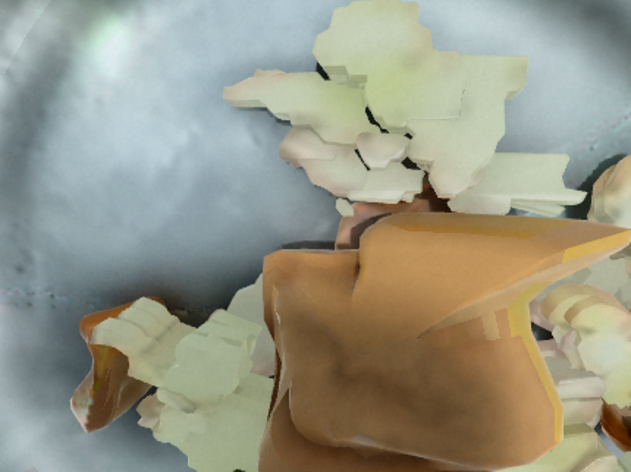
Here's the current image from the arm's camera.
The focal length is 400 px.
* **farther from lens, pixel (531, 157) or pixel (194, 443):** Pixel (194, 443)
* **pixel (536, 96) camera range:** 8.5 centimetres
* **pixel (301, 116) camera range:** 8.2 centimetres
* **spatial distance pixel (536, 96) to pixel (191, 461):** 12.0 centimetres
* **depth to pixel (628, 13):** 7.9 centimetres
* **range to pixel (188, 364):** 8.7 centimetres
